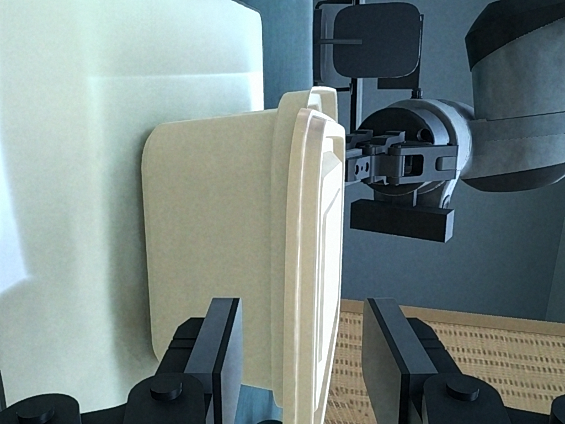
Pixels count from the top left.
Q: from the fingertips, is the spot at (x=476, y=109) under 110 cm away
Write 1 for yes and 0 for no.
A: 1
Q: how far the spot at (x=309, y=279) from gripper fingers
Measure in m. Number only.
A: 0.023
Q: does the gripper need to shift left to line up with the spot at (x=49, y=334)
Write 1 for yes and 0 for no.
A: 1
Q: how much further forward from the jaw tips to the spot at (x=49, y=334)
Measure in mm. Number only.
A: 9
